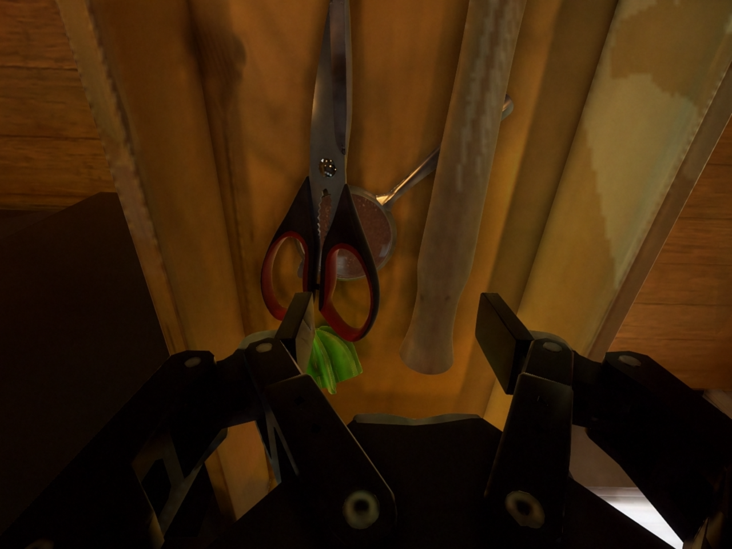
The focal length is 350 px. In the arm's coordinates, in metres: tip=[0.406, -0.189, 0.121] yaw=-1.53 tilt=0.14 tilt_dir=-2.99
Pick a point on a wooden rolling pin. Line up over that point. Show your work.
Wooden rolling pin: at (434, 277)
Going straight down, the gripper lands at: (380, 216)
Gap right in the picture ≈ 0.037 m
Gap up in the picture ≈ -0.035 m
Picture right, in the arm's axes = (cos(yaw), sin(yaw)) = (cos(-1.53), sin(-1.53)) = (0.041, -0.999)
Picture up, in the arm's axes = (-sin(yaw), cos(yaw)) = (0.999, 0.041)
Move = gap right × picture right + gap up × picture up = 0.037 × (0.041, -0.999) + (-0.035) × (0.999, 0.041) = (-0.033, -0.038) m
New position = tip + move = (0.406, -0.189) + (-0.033, -0.038) = (0.373, -0.227) m
Length of the move = √((-0.033)² + (-0.038)²) = 0.050 m
Lined up already (within 0.02 m)? 0.050 ≥ 0.02, so no
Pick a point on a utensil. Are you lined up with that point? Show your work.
Utensil: at (334, 125)
Going straight down, the gripper lands at: (380, 216)
Gap right in the picture ≈ -0.030 m
Gap up in the picture ≈ 0.061 m
Picture right, in the arm's axes = (cos(yaw), sin(yaw)) = (cos(-1.53), sin(-1.53)) = (0.041, -0.999)
Picture up, in the arm's axes = (-sin(yaw), cos(yaw)) = (0.999, 0.041)
Move = gap right × picture right + gap up × picture up = -0.030 × (0.041, -0.999) + 0.061 × (0.999, 0.041) = (0.060, 0.032) m
New position = tip + move = (0.406, -0.189) + (0.060, 0.032) = (0.466, -0.157) m
Length of the move = √(0.060² + 0.032²) = 0.068 m
Lined up (within 0.02 m)? 0.068 ≥ 0.02, so no
